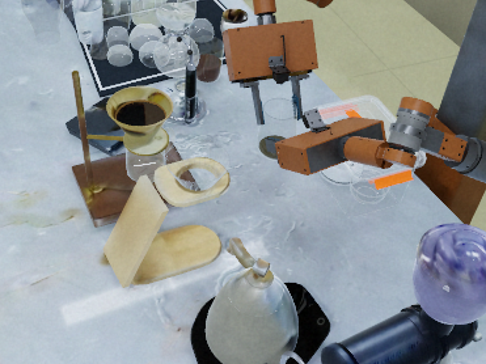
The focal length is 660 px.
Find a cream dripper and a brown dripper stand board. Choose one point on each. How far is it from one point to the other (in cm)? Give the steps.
Cream dripper: pixel (139, 142), depth: about 115.8 cm
Brown dripper stand board: pixel (108, 200), depth: about 125.6 cm
Gap across the image: about 13.0 cm
Depth gap = 125.6 - 115.8 = 9.8 cm
Distance = sqrt(gap across the image^2 + depth gap^2) = sqrt(13.0^2 + 9.8^2) = 16.3 cm
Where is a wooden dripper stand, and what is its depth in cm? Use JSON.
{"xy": [132, 258], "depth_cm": 110.9}
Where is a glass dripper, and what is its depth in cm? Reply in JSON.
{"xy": [191, 159], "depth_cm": 111.1}
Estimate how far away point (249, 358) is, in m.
0.984
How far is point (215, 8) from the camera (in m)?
1.804
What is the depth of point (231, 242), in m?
1.027
